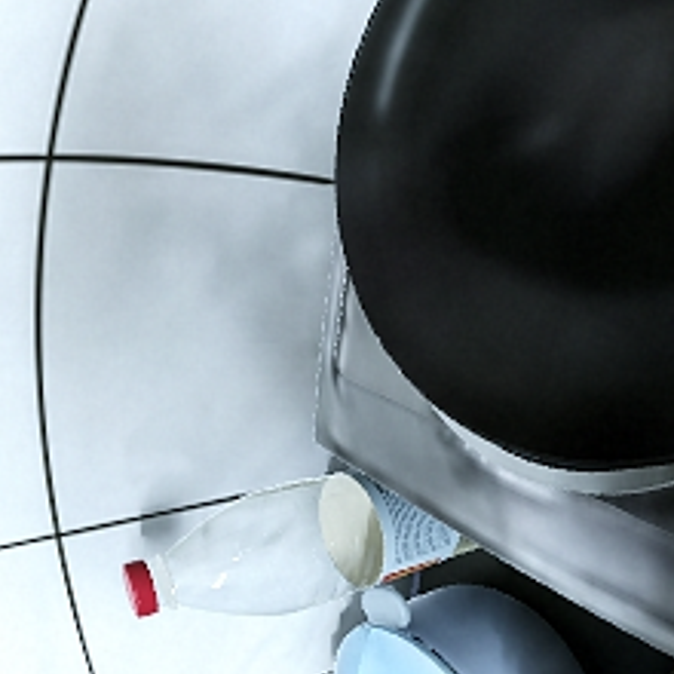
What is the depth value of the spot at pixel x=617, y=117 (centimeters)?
Around 13.2 cm

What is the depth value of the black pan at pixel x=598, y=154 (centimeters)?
Around 13.7 cm

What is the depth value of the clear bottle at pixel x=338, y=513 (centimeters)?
Around 30.7 cm

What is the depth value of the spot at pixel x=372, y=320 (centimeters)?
Around 18.5 cm

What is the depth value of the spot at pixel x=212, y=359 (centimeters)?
Around 33.0 cm

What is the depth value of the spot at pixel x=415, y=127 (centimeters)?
Around 20.2 cm

